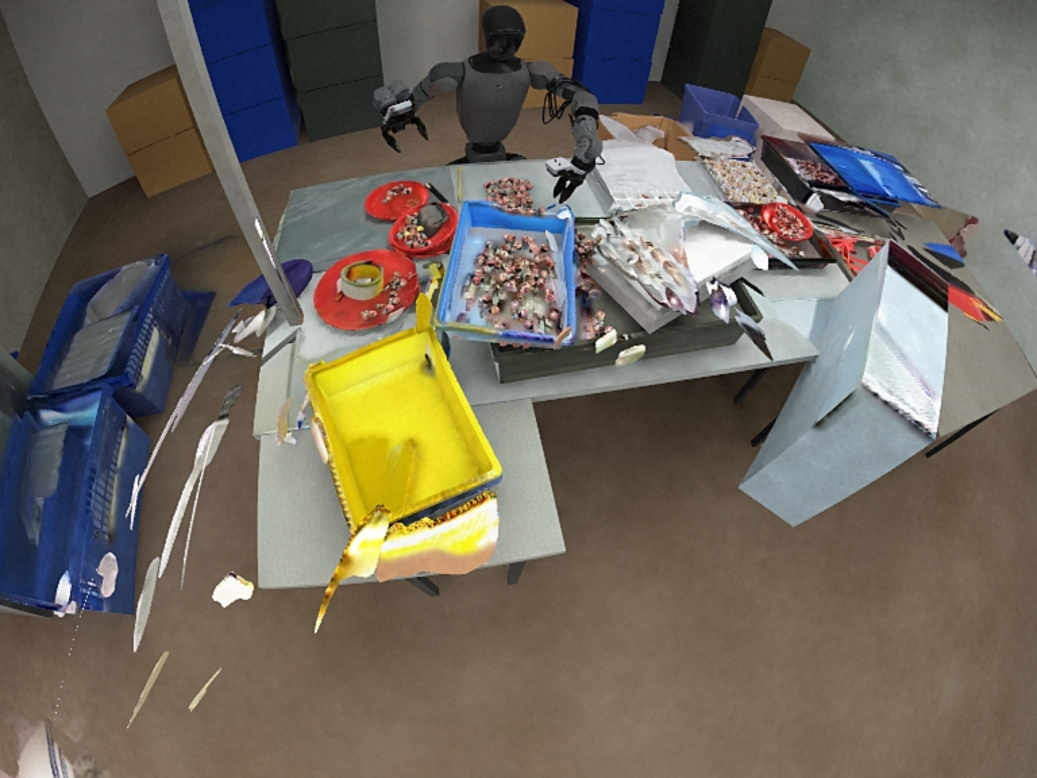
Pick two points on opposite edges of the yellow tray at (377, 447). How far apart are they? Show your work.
True size: about 25.4 cm
Edges: (329, 455), (465, 397)
Size in pixels = sqrt((465 - 329)^2 + (455 - 397)^2) = 148 px
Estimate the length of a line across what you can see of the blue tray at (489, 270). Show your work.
True size: about 24.4 cm
Edges: (445, 267), (573, 280)
Size in pixels = sqrt((573 - 445)^2 + (280 - 267)^2) = 129 px
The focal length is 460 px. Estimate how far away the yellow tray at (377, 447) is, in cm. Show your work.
Distance = focal length * true size / size in pixels = 460 * 25.4 / 148 = 78.9 cm
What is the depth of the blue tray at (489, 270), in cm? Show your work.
Distance = focal length * true size / size in pixels = 460 * 24.4 / 129 = 87.0 cm
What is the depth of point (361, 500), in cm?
74.5
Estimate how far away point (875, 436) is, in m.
0.698
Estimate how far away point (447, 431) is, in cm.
82.6
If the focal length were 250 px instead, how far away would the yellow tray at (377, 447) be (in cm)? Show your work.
Distance = focal length * true size / size in pixels = 250 * 25.4 / 148 = 42.9 cm
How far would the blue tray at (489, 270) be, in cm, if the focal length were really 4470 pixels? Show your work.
Distance = focal length * true size / size in pixels = 4470 * 24.4 / 129 = 845.5 cm
